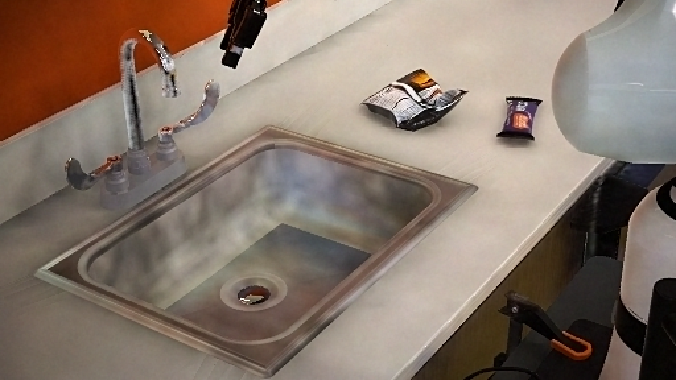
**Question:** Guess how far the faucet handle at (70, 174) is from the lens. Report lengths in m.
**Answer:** 1.33 m

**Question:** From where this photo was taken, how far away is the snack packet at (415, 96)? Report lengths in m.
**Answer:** 1.65 m

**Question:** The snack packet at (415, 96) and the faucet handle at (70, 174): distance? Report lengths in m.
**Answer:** 0.57 m

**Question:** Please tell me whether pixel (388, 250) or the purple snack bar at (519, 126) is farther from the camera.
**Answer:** The purple snack bar at (519, 126)

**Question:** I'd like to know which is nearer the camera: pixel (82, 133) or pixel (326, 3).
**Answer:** Pixel (82, 133)

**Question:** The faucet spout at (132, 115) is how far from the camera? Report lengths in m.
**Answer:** 1.43 m

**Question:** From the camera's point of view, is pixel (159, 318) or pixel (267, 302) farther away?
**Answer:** Pixel (267, 302)

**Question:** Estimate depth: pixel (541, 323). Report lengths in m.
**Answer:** 1.16 m

